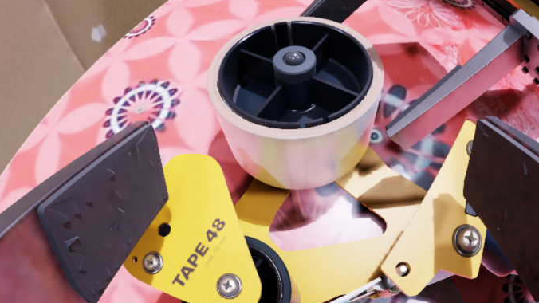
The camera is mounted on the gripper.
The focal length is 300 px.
Q1. How far left or right should I steer the arm to line up with the beige tape roll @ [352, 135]?
A1. right 16 mm

Q2. fingertips—pixel [217, 62] distance?
A2. 93 mm

Q3. I'd like the distance from the camera to the beige tape roll.
A3. 130 mm

